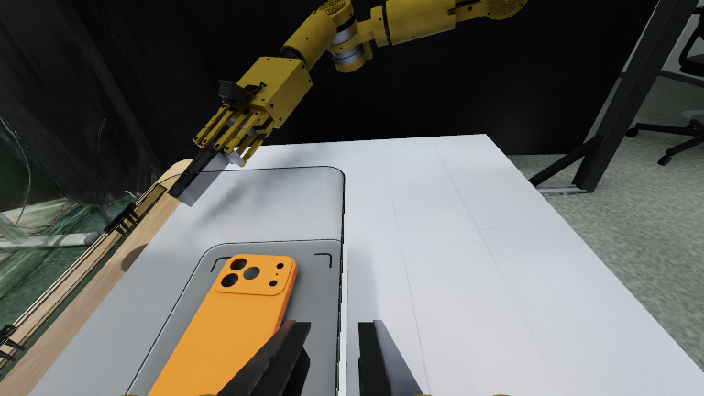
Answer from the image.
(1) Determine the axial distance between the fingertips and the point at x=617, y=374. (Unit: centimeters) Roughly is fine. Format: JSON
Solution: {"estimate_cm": 7}
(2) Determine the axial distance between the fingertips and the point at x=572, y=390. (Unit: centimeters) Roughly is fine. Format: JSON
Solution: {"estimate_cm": 7}
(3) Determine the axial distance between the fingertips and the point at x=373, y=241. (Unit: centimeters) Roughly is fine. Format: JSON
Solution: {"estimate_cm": 17}
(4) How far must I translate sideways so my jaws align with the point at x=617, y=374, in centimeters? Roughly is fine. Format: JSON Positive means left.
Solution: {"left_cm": -20}
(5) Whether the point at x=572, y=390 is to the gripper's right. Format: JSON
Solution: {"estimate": true}
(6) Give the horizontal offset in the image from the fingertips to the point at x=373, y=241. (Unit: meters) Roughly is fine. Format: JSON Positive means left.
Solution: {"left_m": -0.03}
